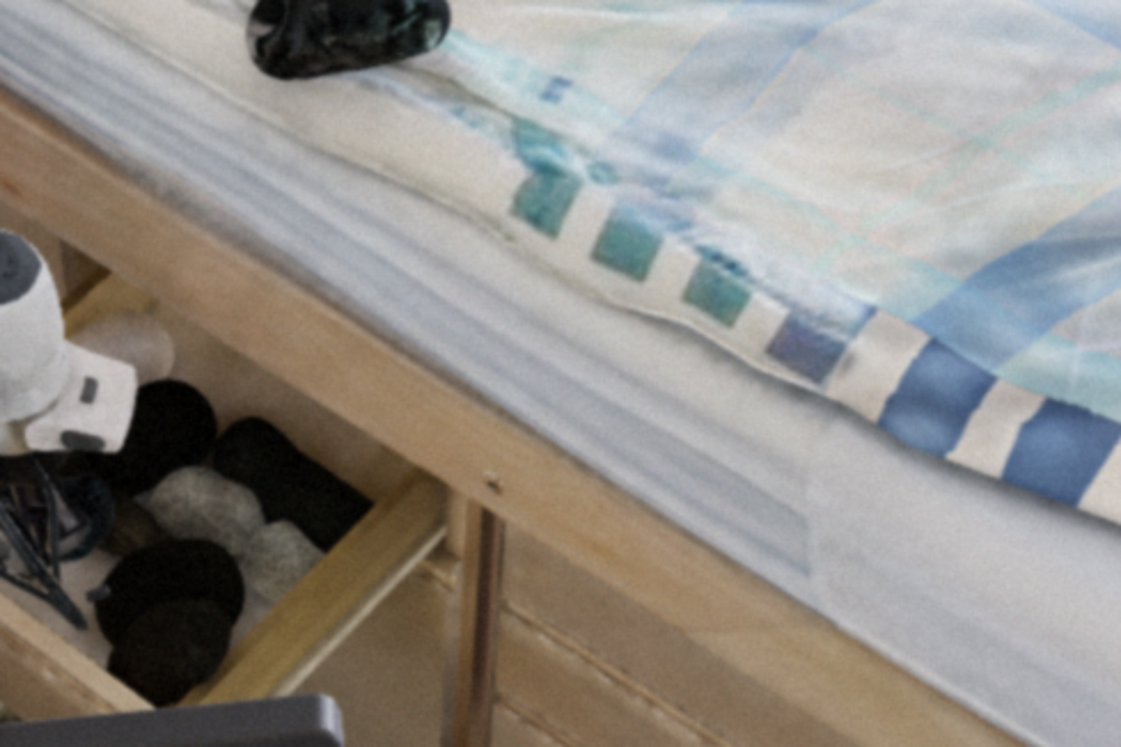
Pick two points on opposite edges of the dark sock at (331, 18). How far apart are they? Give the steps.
Real size ≈ 13.5 cm
Opposite edges: (245, 33), (444, 0)
Size in pixels = √((444 - 245)² + (33 - 0)²) = 202 px
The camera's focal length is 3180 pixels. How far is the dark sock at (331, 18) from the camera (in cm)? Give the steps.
Depth = focal length × real size / size in pixels = 3180 × 13.5 / 202 = 212.5 cm
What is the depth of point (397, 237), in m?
2.054
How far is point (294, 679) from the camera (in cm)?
244.0
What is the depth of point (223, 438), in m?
2.524
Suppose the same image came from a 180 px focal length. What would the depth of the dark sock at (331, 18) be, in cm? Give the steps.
Depth = focal length × real size / size in pixels = 180 × 13.5 / 202 = 12.0 cm
